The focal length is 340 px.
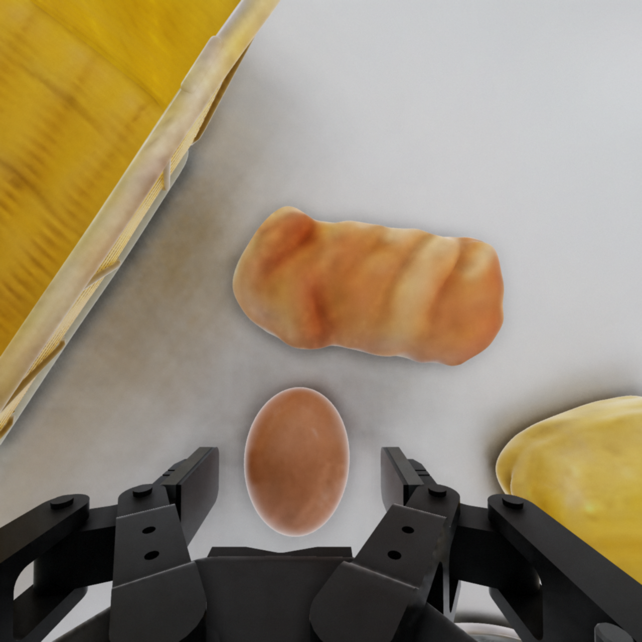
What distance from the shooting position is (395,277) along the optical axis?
0.134 metres

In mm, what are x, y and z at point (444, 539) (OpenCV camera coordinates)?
(27, 47, 73)

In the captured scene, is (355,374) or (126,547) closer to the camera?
(126,547)

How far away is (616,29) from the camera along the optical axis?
172 mm

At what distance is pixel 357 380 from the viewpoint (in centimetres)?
16.8

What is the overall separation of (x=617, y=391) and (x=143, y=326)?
23.8cm

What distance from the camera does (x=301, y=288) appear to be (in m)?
0.131

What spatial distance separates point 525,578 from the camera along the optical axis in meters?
0.083

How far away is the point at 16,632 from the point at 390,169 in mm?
201

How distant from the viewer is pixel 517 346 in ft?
0.551

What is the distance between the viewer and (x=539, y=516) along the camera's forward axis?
0.084 meters

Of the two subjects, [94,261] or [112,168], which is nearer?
[94,261]

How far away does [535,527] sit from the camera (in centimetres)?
7.9

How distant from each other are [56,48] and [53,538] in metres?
0.207

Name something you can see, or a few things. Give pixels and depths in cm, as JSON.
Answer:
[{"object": "orange brown bread roll", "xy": [328, 283], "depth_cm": 13.2}, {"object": "brown egg", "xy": [280, 461], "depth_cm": 12.3}]

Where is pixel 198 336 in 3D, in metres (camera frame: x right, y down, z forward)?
(-0.061, 0.008, 0.168)

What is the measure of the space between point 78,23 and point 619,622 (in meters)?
0.264

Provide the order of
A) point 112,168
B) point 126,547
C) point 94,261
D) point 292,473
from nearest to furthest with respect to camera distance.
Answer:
point 126,547
point 94,261
point 292,473
point 112,168
